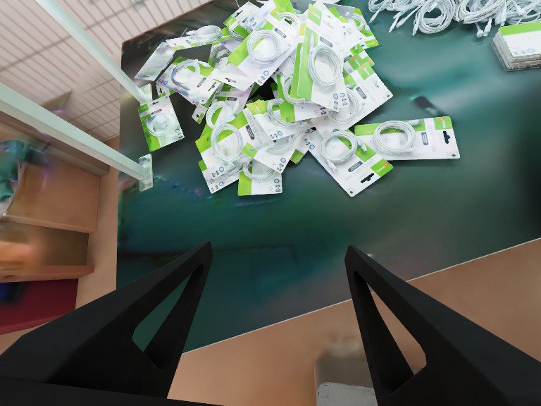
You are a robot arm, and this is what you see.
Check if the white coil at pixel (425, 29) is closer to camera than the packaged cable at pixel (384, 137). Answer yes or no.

No

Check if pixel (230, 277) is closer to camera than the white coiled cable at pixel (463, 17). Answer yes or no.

Yes

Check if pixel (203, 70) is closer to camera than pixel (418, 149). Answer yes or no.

No

